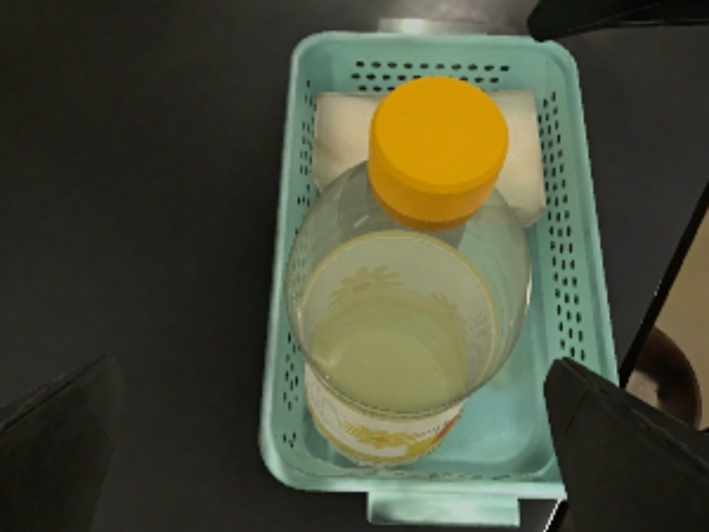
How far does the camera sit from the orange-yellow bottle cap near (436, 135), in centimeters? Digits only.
16.2

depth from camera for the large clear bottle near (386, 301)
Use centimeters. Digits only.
19.9

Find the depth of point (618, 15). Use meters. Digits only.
0.259

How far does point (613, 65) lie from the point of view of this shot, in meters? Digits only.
0.510

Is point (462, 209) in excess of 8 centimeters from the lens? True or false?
True

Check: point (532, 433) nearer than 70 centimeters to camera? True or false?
True

